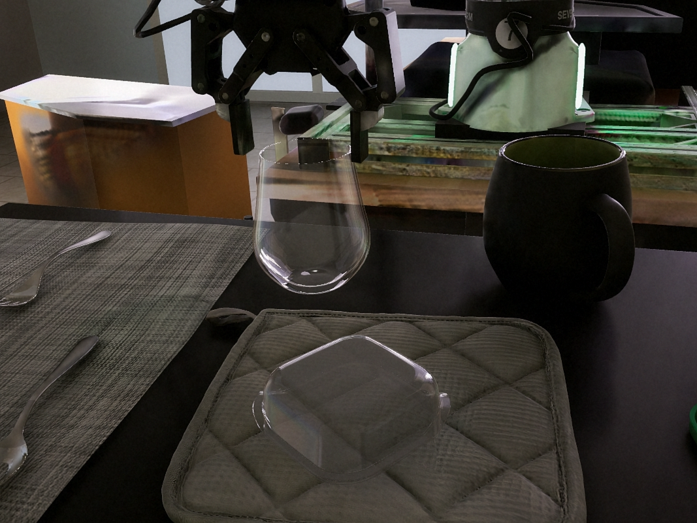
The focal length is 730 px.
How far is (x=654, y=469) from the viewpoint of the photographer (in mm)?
370

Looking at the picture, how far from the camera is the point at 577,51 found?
2.681 ft

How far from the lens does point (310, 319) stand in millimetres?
513

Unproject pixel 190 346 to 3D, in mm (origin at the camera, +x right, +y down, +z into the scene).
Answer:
(-108, 58, 505)

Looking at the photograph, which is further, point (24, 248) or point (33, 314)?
point (24, 248)

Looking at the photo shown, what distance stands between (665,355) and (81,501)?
0.355 metres

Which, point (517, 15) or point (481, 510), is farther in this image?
point (517, 15)

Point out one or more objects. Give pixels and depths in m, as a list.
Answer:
- clear stemless glass (294, 195): 0.516 m
- fork (26, 292): 0.581 m
- spoon (11, 449): 0.402 m
- mug (581, 209): 0.478 m

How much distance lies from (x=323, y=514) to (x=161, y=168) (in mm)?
1907

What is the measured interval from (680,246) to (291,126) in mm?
493

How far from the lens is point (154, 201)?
2194 millimetres

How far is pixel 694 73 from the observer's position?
122.1cm

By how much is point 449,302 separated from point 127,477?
0.859ft

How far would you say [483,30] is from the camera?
80.5cm

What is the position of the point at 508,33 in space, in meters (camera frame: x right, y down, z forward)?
(0.174, -0.248, 0.788)

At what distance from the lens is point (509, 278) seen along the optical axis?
523mm

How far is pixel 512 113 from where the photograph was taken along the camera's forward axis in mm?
817

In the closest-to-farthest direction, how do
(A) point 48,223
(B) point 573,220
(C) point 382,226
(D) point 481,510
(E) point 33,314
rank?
(D) point 481,510 < (B) point 573,220 < (E) point 33,314 < (A) point 48,223 < (C) point 382,226
